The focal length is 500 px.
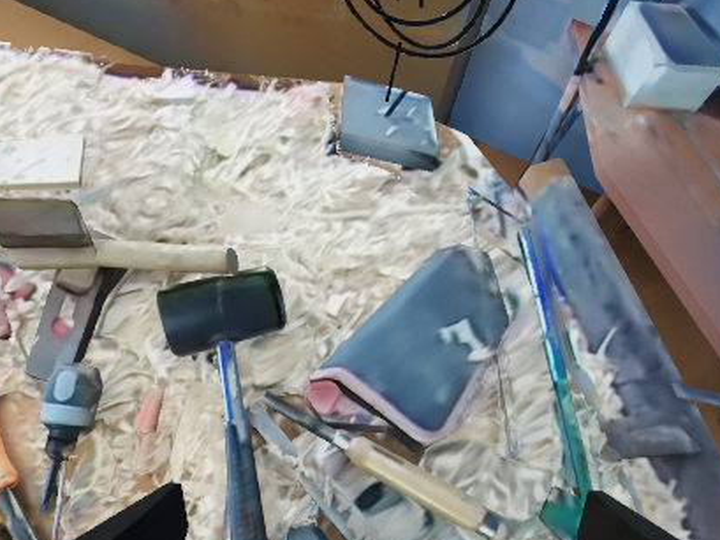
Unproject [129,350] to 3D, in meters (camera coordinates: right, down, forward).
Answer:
(-0.190, 0.069, 0.414)

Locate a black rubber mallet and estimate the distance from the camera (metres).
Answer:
(240, 305), 0.401 metres

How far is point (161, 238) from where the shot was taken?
47.7cm

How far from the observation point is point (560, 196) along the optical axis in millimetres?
557

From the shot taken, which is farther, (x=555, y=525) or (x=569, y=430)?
(x=569, y=430)

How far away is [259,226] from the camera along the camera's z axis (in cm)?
49.8

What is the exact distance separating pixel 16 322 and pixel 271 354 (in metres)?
0.209

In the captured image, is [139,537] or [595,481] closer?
[139,537]

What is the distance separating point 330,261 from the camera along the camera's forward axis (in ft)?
1.585

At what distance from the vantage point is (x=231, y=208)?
0.505 metres

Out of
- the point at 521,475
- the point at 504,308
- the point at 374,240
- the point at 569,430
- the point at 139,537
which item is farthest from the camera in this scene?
the point at 374,240

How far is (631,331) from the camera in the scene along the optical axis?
0.465 metres

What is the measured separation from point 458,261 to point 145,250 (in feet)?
0.901

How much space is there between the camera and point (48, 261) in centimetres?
38.5

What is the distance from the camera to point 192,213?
0.497 metres

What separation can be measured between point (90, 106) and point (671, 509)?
689 millimetres

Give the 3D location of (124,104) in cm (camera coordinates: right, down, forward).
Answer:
(-25.7, -17.7, 58.0)

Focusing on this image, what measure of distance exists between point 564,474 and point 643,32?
1.090 m
